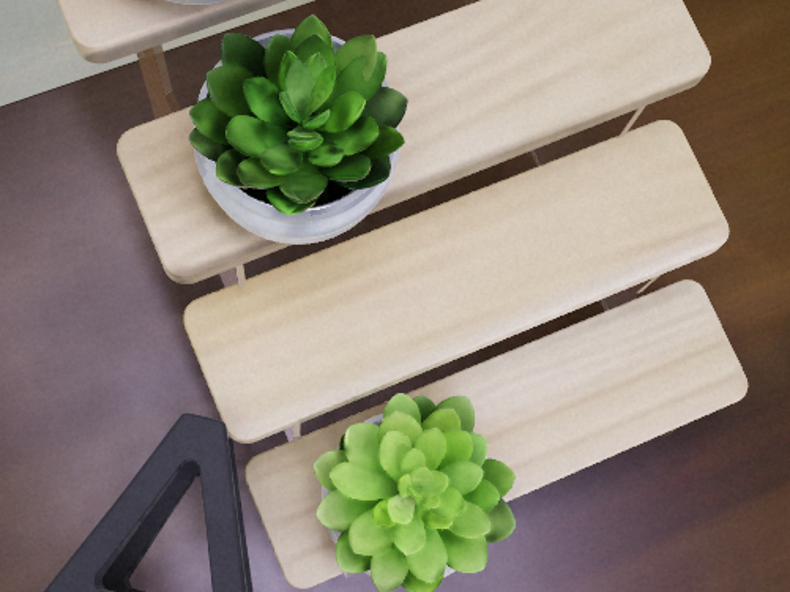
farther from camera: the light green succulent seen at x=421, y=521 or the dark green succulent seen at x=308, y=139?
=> The light green succulent.
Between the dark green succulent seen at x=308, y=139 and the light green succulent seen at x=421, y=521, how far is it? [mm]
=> 149mm.
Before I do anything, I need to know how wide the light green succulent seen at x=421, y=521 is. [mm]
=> 60mm.
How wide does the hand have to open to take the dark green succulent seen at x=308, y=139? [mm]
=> 61mm.
